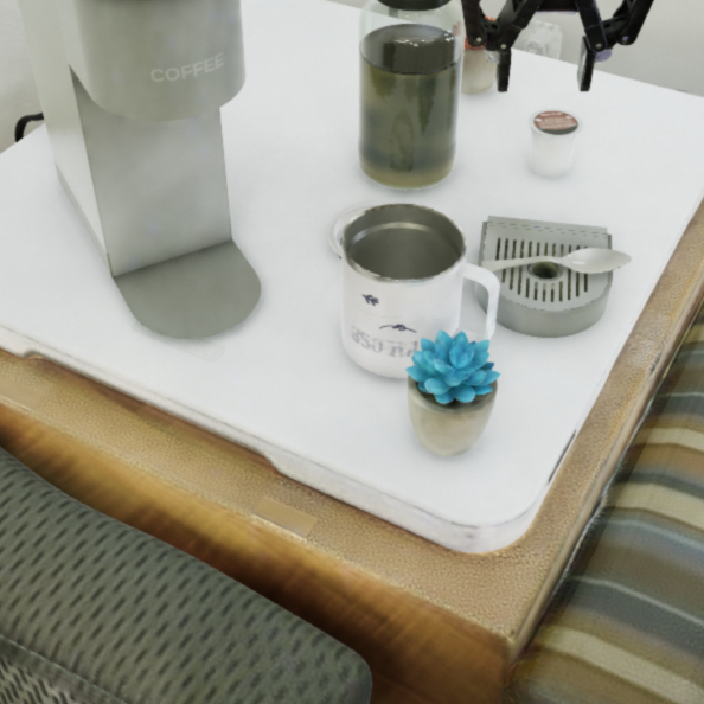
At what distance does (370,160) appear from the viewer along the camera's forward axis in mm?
942

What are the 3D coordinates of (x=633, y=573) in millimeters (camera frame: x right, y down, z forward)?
(194, 152, 719)

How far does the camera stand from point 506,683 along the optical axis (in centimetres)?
69.1

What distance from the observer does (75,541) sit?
0.74 metres

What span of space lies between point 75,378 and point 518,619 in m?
0.39

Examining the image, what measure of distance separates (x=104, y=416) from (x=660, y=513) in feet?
1.38

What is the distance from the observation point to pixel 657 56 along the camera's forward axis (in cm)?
148.0

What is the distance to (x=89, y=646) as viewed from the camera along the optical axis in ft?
2.23

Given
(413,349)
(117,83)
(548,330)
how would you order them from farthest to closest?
(548,330), (413,349), (117,83)

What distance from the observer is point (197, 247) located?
2.883ft

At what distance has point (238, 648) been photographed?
0.68 meters

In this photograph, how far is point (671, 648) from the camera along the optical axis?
678 mm

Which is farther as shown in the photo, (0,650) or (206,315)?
(206,315)

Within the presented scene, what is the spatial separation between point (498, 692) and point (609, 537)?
13.5cm

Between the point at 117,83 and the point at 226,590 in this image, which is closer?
the point at 117,83

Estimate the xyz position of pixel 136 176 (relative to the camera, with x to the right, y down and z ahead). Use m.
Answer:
(-0.166, -0.135, 0.806)

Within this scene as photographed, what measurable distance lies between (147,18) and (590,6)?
0.31 metres
